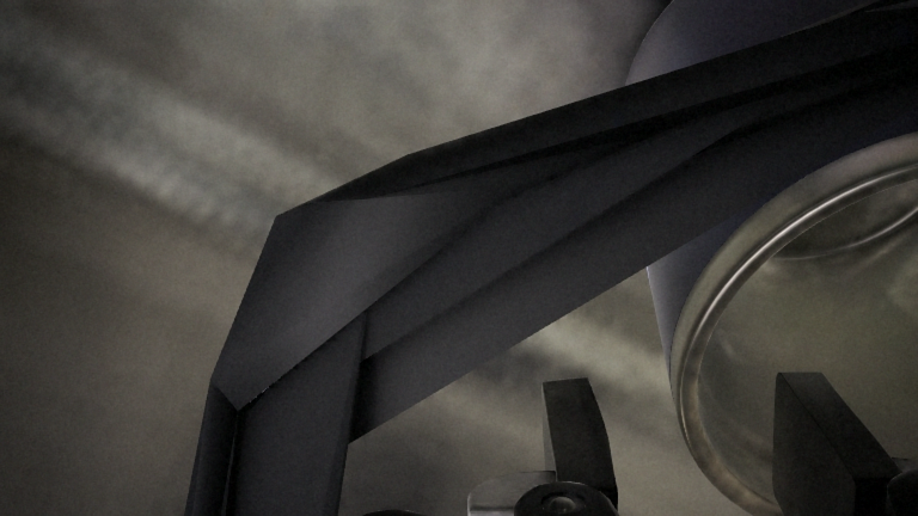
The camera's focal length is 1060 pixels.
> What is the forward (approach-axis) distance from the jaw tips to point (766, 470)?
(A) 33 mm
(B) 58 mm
A
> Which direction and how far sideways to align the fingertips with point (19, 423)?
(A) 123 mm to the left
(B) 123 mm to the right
A
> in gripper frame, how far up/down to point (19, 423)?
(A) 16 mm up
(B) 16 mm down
B
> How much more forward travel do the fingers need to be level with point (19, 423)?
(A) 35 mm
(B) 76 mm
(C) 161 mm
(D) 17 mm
A
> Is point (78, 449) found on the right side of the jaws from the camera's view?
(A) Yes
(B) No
B
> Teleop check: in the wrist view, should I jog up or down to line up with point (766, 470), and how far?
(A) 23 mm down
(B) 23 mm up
A
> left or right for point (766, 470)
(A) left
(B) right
B
